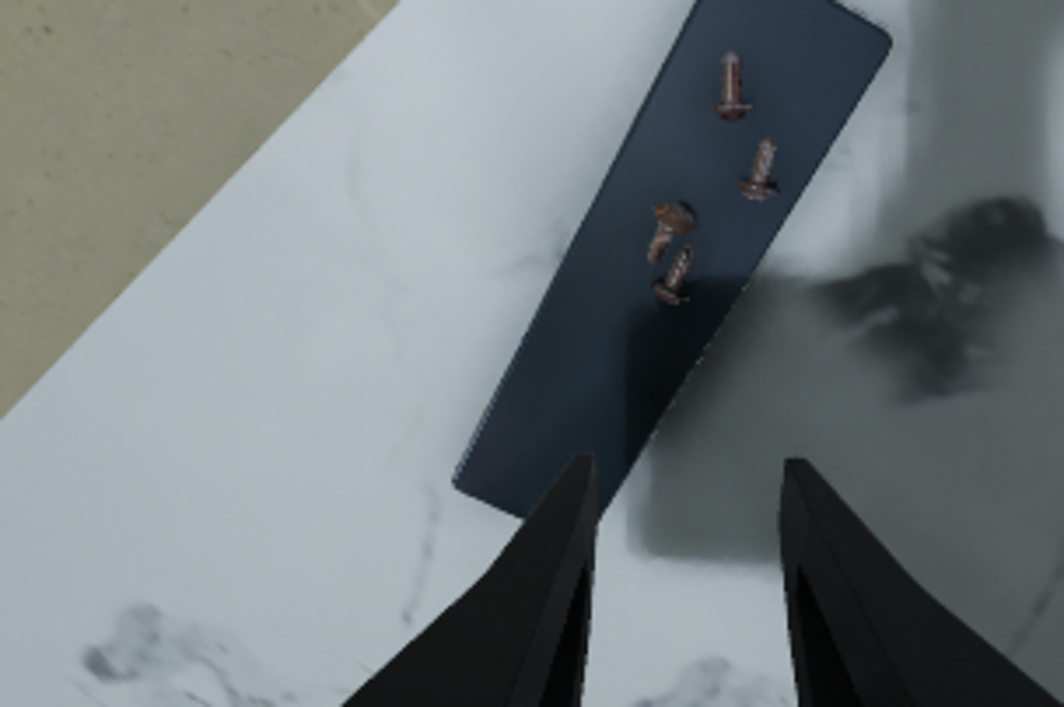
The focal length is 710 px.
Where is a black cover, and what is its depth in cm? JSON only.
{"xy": [813, 68], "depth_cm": 11.9}
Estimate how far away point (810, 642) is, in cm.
9.2
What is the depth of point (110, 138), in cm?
96.1
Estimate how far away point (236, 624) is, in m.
0.181
